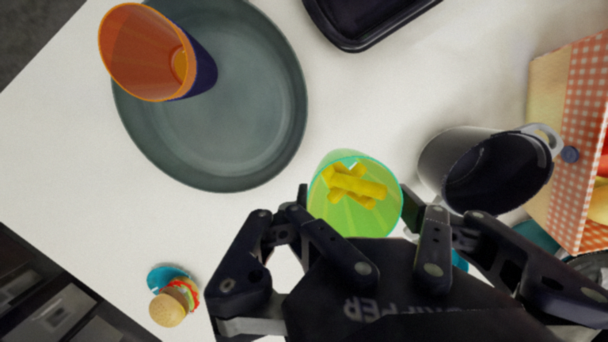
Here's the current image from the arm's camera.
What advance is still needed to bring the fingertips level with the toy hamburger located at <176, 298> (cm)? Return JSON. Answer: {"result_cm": 8.6}
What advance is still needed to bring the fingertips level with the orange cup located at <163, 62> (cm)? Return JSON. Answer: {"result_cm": 10.6}
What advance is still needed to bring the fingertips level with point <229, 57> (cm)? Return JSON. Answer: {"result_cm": 13.9}
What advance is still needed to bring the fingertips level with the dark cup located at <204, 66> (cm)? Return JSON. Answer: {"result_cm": 7.6}
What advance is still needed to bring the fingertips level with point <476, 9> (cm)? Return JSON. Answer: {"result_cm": 15.5}
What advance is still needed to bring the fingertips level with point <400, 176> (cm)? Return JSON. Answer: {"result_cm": 15.2}
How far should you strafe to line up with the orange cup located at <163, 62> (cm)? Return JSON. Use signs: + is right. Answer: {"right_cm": -21.3}
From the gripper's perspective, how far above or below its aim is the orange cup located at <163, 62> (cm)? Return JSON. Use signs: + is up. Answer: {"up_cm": 11.4}
